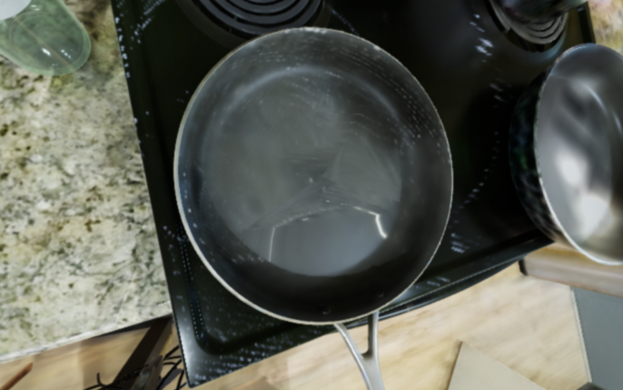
* **the black frying pan at (350, 152) z distance from camera:** 27 cm.
* **pixel (351, 258) z distance from camera:** 26 cm.
* **pixel (53, 321) z distance from camera:** 22 cm.
* **pixel (570, 107) z distance from camera:** 41 cm.
* **pixel (146, 192) z distance from camera:** 25 cm.
* **pixel (414, 92) z distance from camera:** 25 cm.
